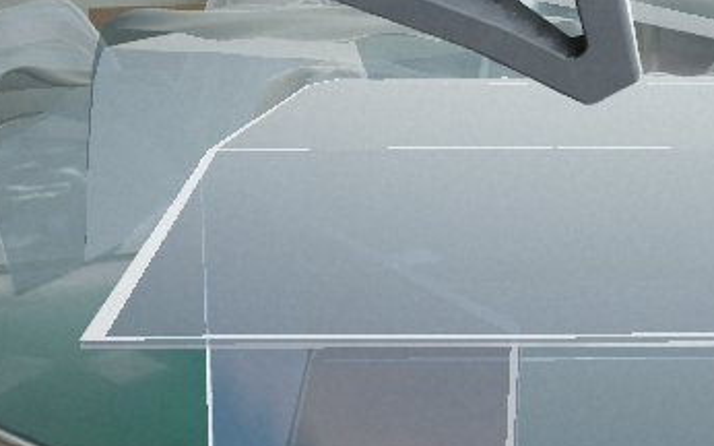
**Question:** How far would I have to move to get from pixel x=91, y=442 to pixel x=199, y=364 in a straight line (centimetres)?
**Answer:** 6.1 cm

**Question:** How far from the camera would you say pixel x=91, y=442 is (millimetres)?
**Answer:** 245 mm

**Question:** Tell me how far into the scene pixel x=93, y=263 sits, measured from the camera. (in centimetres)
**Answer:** 43.7 cm

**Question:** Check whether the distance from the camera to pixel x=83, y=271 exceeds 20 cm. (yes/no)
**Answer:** Yes

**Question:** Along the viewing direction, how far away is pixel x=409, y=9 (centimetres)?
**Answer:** 17.7 cm

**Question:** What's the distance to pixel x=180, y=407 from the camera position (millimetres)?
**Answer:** 267 mm

